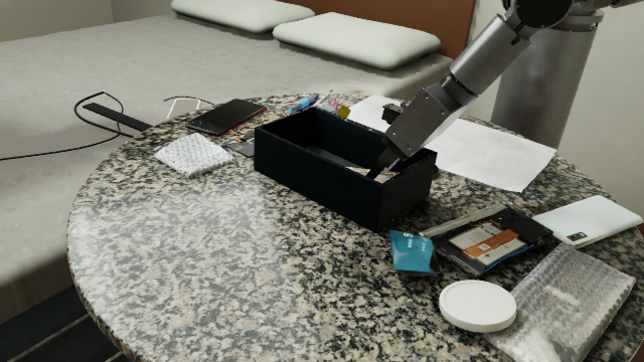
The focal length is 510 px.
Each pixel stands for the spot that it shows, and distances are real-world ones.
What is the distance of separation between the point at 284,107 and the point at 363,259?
0.49 m

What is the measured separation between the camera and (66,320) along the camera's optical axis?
1003 millimetres

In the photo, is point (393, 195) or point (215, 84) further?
point (215, 84)

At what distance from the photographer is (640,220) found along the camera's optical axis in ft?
2.35

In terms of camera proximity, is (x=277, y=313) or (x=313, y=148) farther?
(x=313, y=148)

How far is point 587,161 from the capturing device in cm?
203.6

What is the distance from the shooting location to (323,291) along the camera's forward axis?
56.3 cm

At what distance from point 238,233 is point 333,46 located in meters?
1.47

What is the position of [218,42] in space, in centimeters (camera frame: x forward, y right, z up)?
(218.0, -44.3, 59.5)

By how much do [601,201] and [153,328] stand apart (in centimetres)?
64.2

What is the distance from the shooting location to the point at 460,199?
2.459ft

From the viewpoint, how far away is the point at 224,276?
57.5 cm

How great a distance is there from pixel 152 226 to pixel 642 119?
6.138 feet

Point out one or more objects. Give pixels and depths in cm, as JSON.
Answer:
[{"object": "bubble wrap pouch", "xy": [195, 160], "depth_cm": 78.9}, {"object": "blue packet", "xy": [407, 250], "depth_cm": 58.4}, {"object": "black box", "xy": [325, 179], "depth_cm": 68.7}, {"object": "opened phone", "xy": [482, 242], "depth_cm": 63.3}, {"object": "white disc", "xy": [470, 307], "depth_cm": 52.5}, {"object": "white phone", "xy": [565, 222], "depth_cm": 69.6}]

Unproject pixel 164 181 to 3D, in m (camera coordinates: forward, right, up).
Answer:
(0.744, -0.231, -0.001)

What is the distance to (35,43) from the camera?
6.612 feet

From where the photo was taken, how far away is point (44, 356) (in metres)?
0.99

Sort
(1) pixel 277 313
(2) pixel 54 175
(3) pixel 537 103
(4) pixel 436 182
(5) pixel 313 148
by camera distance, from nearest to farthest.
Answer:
(1) pixel 277 313 < (4) pixel 436 182 < (5) pixel 313 148 < (3) pixel 537 103 < (2) pixel 54 175
